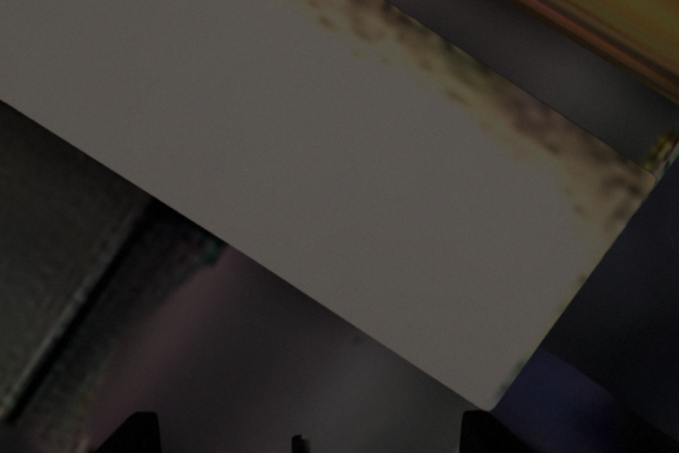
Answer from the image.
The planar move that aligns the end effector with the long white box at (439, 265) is 23mm to the right and 0mm up.
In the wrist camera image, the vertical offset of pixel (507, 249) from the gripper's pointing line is 3mm up.
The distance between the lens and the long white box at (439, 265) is 144mm.
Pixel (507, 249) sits 143mm from the camera.
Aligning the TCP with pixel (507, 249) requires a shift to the right.
